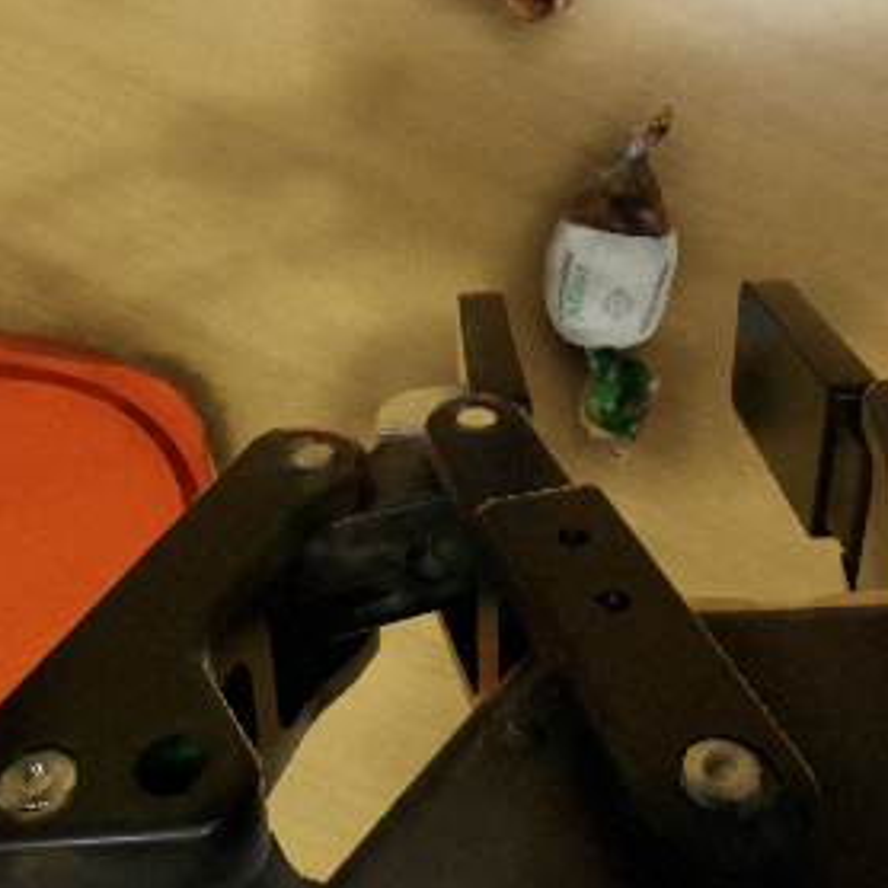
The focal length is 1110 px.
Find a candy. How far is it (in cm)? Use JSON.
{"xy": [602, 237], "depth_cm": 18.2}
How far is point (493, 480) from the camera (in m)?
0.111
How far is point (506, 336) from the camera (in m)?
0.149
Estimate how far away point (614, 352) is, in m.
0.196
